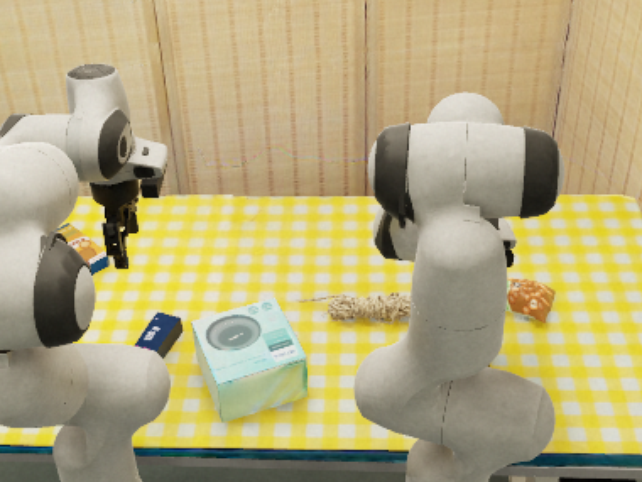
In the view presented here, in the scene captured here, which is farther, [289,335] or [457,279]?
[289,335]

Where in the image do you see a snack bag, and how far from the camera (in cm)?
[526,291], 189.6 cm

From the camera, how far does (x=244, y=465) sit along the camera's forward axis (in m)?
1.696

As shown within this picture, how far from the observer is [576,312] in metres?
1.920

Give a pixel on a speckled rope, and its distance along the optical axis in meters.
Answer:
[402,306], 1.893 meters

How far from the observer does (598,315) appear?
191.1 centimetres

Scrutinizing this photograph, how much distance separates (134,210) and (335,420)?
495mm

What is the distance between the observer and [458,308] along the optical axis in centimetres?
112.3

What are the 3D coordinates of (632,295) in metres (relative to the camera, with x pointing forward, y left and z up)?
(1.950, -0.592, -0.102)

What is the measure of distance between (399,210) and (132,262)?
41.33 inches

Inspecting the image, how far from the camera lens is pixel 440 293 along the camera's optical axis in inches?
44.09

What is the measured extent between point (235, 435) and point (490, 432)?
590 millimetres

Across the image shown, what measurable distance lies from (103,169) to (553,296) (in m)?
0.958

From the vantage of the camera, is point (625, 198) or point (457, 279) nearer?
point (457, 279)

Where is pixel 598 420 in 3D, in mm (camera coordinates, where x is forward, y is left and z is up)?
(1722, -464, -299)

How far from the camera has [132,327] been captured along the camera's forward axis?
6.294 ft

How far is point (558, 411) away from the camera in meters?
1.737

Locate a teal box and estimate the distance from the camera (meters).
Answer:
(262, 349), 1.730 meters

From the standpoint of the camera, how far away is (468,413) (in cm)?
125.4

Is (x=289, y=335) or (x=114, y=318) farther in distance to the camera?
(x=114, y=318)
